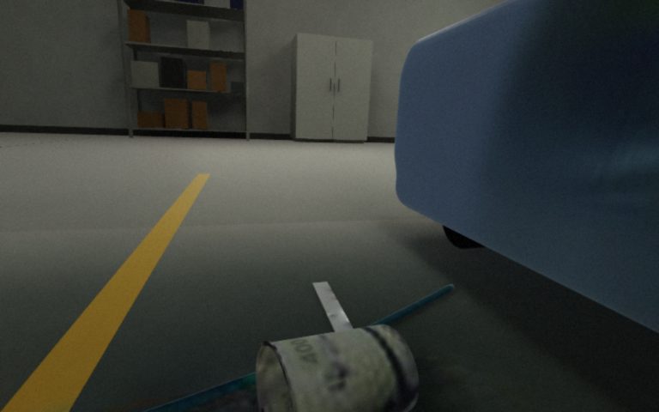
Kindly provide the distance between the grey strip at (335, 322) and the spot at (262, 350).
0.142 meters

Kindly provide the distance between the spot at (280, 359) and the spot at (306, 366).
0.016 meters

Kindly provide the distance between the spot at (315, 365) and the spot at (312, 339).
0.023 meters

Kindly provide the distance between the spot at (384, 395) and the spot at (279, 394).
0.078 meters

